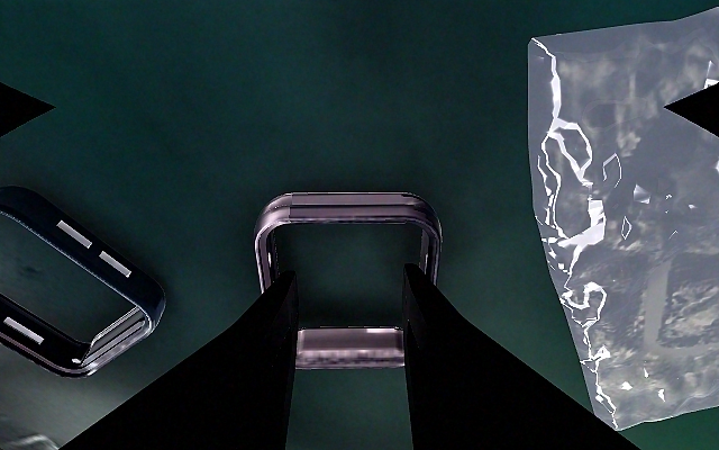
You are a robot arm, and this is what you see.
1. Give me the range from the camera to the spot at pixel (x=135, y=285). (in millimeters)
126
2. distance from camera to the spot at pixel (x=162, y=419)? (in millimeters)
68
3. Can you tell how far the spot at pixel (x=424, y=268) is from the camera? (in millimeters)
125
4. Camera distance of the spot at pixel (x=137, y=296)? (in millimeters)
125
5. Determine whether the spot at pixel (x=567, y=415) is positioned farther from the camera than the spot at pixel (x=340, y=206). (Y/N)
N
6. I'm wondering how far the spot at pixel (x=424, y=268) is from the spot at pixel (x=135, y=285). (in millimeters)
72
